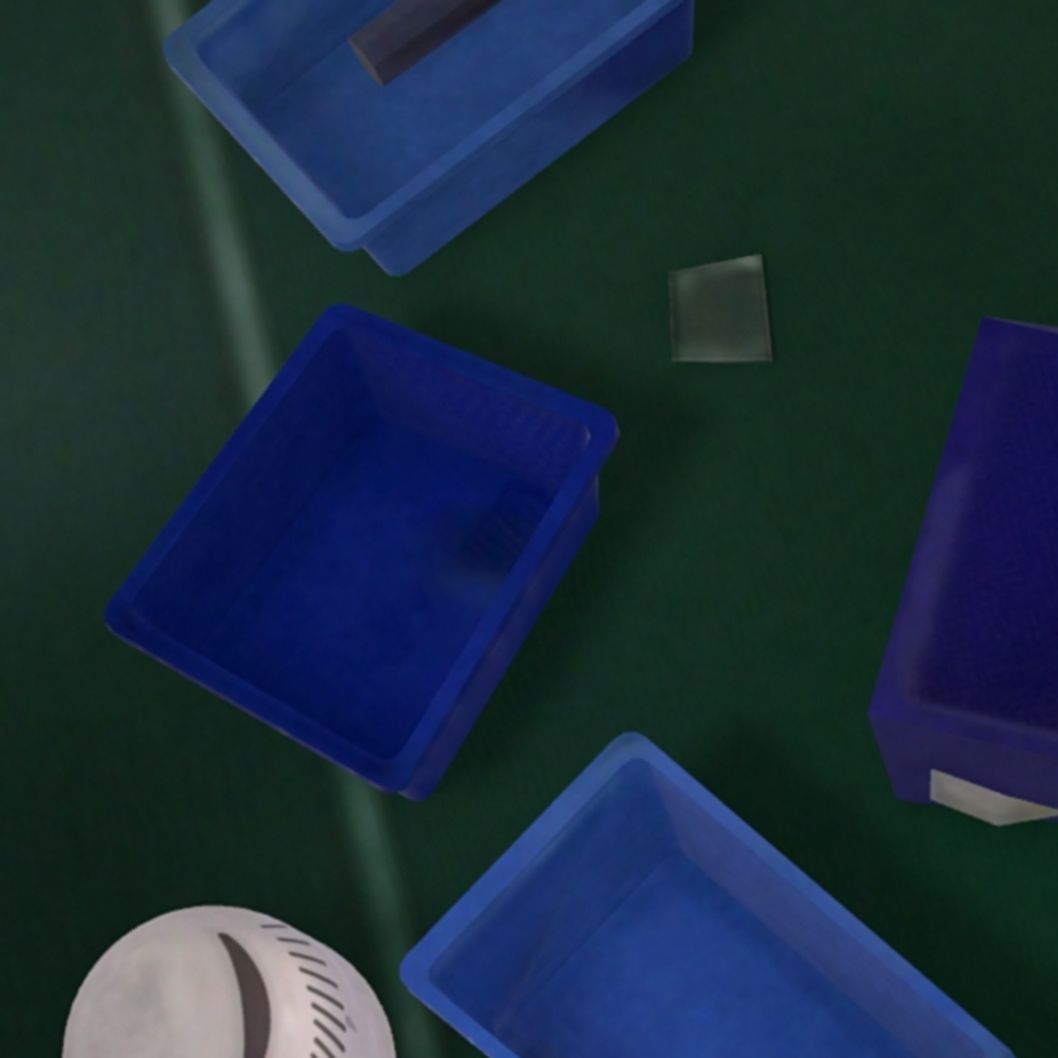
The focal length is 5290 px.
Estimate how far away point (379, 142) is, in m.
1.56
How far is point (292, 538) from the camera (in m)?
1.51
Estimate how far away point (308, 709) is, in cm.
149.1
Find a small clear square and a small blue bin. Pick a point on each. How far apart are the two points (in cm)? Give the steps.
Small clear square: at (736, 308), depth ≈ 152.3 cm
Small blue bin: at (292, 607), depth ≈ 150.4 cm
Difference across the image ≈ 15.2 cm
Depth difference = 152.3 - 150.4 = 1.9 cm
Straight-line distance = sqrt(difference across the image^2 + depth difference^2) = sqrt(15.2^2 + 1.9^2) = 15.3 cm
